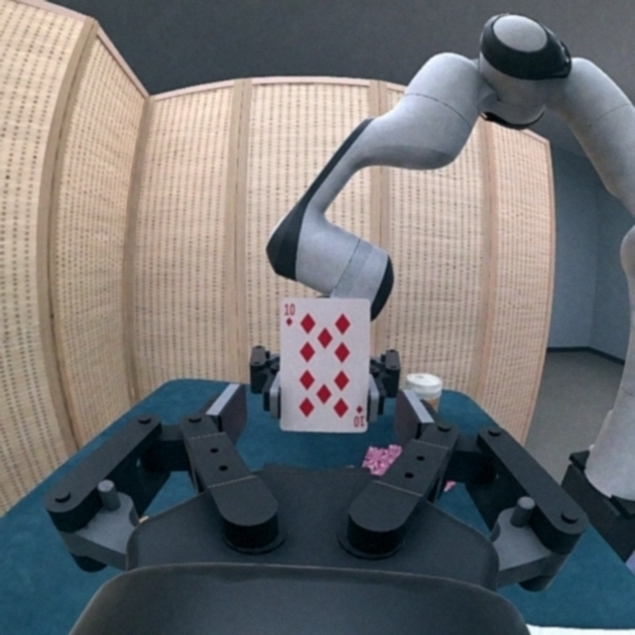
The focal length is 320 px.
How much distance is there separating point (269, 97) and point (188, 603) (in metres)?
1.29

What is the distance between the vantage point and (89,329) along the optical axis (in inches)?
31.71

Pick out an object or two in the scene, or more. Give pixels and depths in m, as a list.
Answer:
- playing card (321, 354): 0.200 m

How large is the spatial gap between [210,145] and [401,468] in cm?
123.1

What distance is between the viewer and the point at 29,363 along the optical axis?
0.53m

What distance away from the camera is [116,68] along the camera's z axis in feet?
2.21

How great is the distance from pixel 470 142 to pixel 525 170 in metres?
0.34

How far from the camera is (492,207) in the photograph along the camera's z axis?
3.640 ft

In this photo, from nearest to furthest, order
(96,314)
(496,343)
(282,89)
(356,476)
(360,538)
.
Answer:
(360,538) → (356,476) → (96,314) → (282,89) → (496,343)

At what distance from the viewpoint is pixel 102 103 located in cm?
67.0

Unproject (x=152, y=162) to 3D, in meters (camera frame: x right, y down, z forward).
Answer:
(-0.649, -0.610, 1.028)

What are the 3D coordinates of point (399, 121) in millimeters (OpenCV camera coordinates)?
(103, -246, 337)

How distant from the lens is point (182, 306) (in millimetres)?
1111

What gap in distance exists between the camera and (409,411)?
123 millimetres

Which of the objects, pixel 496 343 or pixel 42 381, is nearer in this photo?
pixel 42 381

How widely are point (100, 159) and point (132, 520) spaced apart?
3.574ft

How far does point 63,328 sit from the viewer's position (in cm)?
65.2

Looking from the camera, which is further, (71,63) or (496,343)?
(496,343)
